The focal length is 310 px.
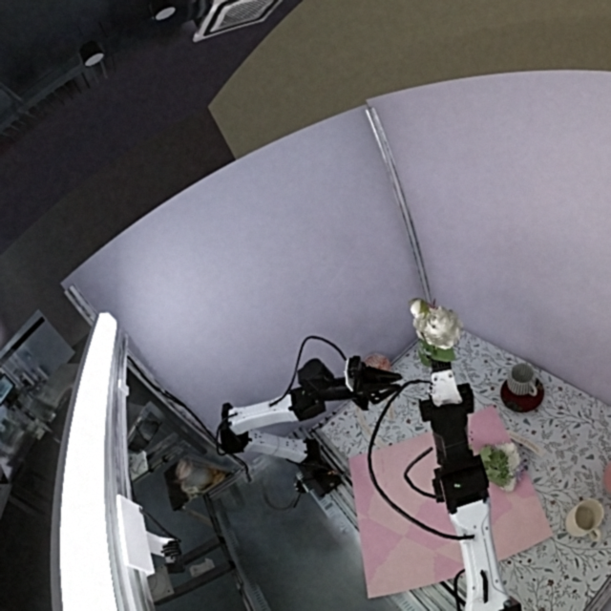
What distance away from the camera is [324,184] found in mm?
897

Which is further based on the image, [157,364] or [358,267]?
[358,267]

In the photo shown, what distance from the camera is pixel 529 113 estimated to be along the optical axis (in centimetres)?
46.9

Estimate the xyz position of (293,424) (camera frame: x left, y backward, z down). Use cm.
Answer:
(4.7, -117.0, 46.7)

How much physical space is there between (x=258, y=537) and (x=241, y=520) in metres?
0.103

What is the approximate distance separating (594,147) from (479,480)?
0.666 metres

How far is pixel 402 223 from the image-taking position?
42.92 inches

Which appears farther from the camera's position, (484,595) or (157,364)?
(157,364)

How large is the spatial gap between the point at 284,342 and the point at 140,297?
474mm

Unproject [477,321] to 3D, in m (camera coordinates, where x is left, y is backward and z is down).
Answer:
(-0.667, -1.086, 0.061)

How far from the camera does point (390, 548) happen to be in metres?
0.676

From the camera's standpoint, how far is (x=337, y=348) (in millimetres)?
675

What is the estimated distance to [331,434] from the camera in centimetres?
109.6

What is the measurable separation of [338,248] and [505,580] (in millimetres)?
1115

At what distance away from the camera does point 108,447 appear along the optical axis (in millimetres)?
391

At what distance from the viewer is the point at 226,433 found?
752mm

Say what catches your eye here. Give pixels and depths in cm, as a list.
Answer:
- cream mug (591,514): 44.9 cm
- white peony spray (440,337): 44.6 cm

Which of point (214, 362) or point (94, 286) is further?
point (214, 362)
